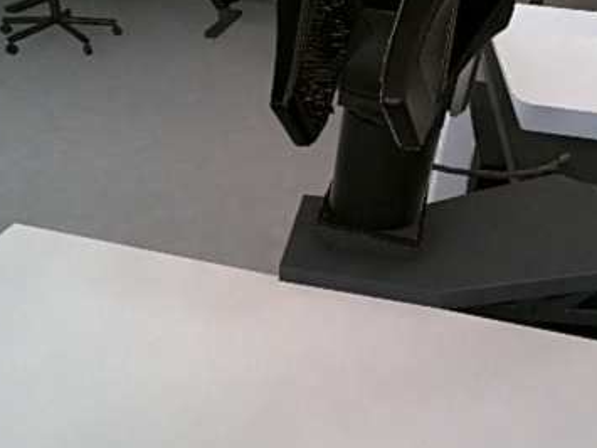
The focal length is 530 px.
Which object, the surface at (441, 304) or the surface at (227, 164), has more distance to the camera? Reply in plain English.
That's the surface at (227, 164).

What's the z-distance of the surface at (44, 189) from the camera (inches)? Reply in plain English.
Depth: 71.2 inches.

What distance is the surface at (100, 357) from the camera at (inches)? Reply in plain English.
Somewhere near 13.3 inches.

